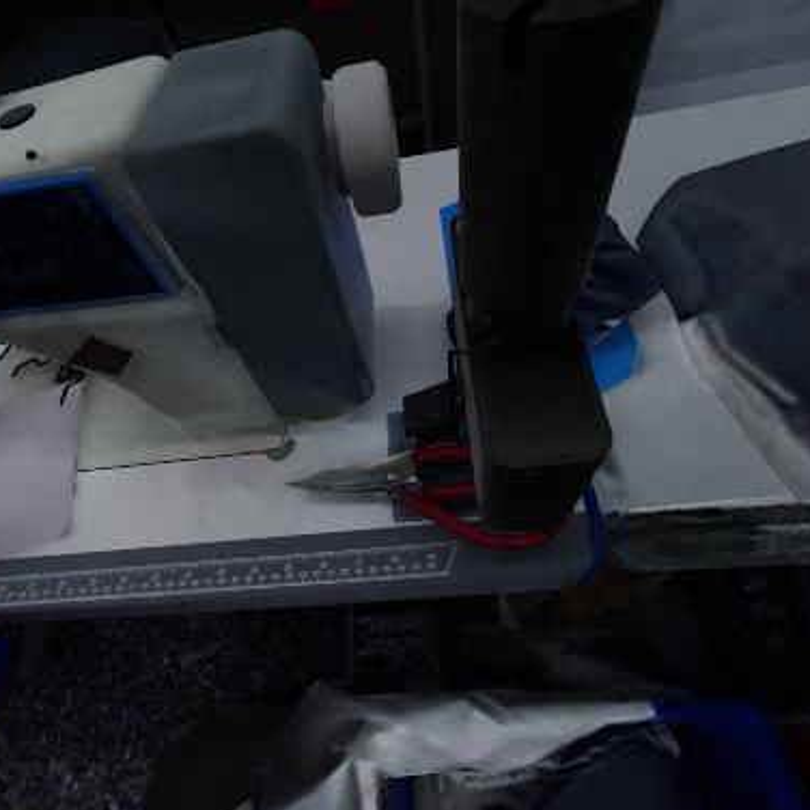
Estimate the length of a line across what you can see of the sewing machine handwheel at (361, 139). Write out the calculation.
True span ≈ 3.8 cm
Opposite edges: (327, 145), (396, 135)
Span in pixels = √((396 - 327)² + (145 - 135)²) = 70 px
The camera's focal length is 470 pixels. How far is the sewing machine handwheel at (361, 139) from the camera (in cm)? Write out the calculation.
Distance from the camera = focal length · true span / span in pixels = 470 · 3.8 / 70 = 25.5 cm
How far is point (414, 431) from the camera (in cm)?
26.1
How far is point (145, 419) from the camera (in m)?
0.430
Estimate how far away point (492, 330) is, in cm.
18.8
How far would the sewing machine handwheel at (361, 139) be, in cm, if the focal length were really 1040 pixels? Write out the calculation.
Distance from the camera = focal length · true span / span in pixels = 1040 · 3.8 / 70 = 56.5 cm
